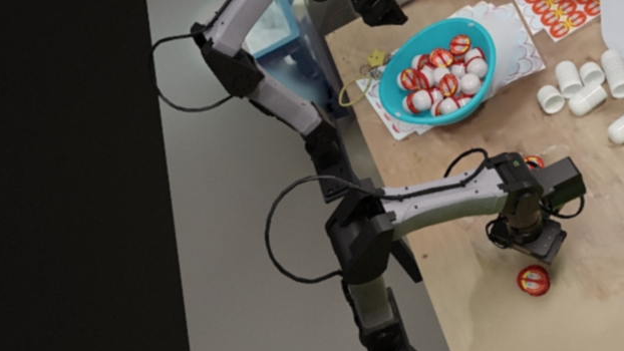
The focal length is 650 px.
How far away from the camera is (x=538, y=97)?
52.14 inches

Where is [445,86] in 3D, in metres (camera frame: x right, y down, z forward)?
(0.292, -0.193, 1.393)

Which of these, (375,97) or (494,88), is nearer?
(494,88)

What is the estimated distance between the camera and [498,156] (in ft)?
3.03

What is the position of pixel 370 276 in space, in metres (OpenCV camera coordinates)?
(0.083, 0.142, 0.914)

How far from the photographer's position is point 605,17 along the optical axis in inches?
50.10

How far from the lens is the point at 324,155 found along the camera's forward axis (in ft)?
4.72

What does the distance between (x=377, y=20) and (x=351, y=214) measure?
41.7 centimetres

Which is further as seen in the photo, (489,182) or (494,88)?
(494,88)

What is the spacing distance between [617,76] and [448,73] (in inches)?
13.75

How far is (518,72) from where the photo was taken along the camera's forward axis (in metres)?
1.41

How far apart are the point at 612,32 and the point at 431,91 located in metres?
0.39

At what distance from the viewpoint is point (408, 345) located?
3.959 ft

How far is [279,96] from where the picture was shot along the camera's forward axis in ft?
4.18

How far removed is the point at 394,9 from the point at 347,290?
0.51m

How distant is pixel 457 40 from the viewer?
1.43m
